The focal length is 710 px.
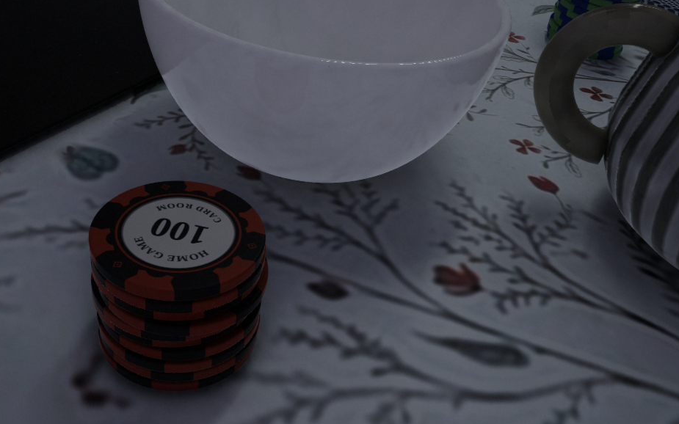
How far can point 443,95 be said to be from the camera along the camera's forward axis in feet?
0.67

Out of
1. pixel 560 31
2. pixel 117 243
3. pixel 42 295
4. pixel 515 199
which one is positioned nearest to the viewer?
pixel 117 243

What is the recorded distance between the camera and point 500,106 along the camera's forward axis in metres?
0.31

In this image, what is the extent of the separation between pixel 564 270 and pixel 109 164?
153 millimetres

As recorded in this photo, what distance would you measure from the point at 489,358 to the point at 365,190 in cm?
7.8

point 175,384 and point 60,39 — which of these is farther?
point 60,39

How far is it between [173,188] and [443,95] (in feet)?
0.27

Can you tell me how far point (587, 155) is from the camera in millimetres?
247

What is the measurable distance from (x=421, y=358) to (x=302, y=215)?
0.214 ft

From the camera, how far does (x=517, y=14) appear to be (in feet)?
1.33

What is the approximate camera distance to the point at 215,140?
0.23m

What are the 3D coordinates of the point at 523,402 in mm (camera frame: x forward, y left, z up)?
(183, -47, -49)

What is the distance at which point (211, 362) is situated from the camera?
167 millimetres

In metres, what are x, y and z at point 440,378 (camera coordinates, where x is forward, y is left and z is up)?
(0.186, -0.026, -0.043)

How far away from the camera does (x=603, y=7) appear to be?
22.2 cm

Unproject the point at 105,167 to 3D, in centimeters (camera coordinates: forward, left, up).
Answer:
(23.6, 7.8, 1.5)

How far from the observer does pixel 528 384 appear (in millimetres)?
189

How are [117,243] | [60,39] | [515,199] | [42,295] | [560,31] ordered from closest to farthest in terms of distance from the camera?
[117,243]
[42,295]
[560,31]
[515,199]
[60,39]

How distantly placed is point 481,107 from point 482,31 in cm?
6.2

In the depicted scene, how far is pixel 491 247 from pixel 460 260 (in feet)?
0.05

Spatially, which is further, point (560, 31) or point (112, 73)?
point (112, 73)

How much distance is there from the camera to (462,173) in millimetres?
265

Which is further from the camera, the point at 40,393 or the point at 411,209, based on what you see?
the point at 411,209
